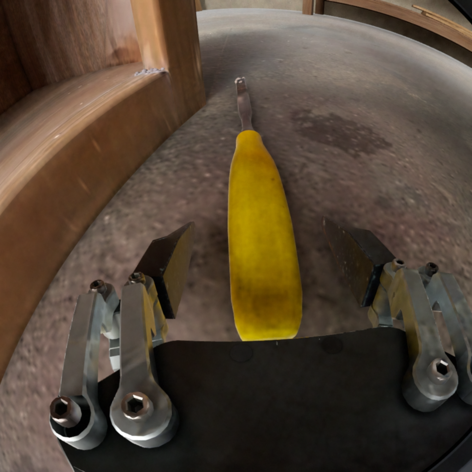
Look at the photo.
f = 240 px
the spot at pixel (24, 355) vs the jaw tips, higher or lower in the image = lower
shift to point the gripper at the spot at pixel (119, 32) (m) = 0.146 left; 0.174 up
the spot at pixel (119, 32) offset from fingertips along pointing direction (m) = 0.143
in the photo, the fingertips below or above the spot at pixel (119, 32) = below
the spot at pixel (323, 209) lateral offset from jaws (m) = 0.046 right
